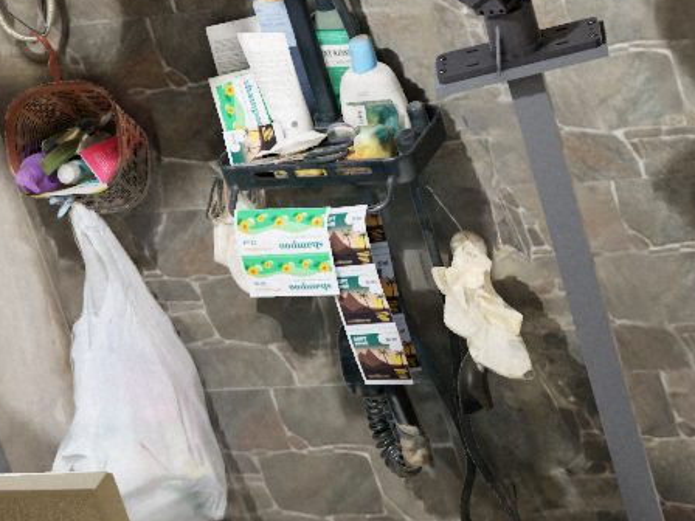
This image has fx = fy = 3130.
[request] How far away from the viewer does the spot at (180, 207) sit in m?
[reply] 4.40
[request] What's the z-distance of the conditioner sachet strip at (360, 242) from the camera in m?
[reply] 4.06
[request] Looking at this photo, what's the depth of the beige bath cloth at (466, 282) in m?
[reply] 4.13
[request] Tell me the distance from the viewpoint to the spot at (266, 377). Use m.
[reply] 4.51
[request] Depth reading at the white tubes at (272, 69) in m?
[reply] 4.13
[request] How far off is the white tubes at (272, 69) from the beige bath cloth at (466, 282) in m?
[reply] 0.38
